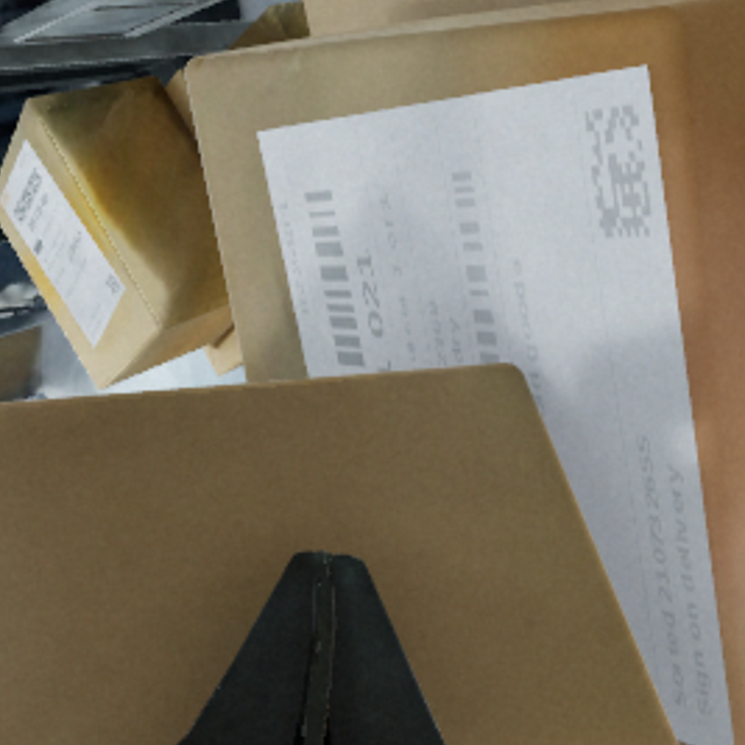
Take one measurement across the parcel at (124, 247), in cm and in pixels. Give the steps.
True size ≈ 18.5 cm
Edge pixels: (59, 92), (171, 359)
Apparent size = √((171 - 59)² + (359 - 92)²) = 290 px
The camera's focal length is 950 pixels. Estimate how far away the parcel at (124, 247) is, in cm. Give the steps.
Distance = focal length × true size / apparent size = 950 × 18.5 / 290 = 60.6 cm
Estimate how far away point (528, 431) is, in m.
0.129
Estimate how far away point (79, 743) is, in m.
0.086
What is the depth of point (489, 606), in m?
0.112
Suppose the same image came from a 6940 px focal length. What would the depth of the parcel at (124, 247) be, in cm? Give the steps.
Distance = focal length × true size / apparent size = 6940 × 18.5 / 290 = 442.7 cm
